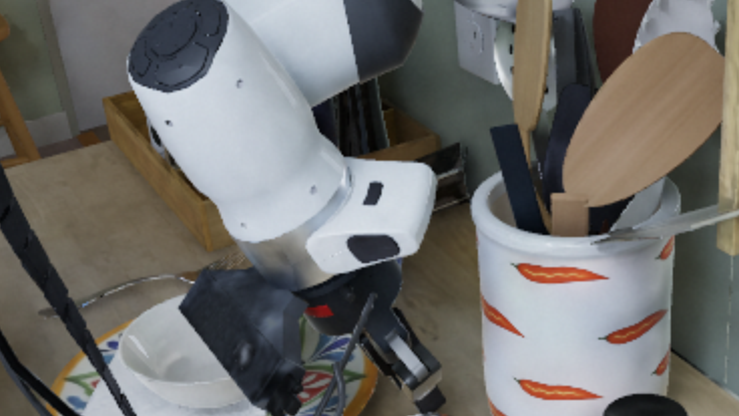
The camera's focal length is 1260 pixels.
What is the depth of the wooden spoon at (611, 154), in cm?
74.9
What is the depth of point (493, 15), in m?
0.90
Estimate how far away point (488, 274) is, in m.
0.87
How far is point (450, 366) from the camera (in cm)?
102.5
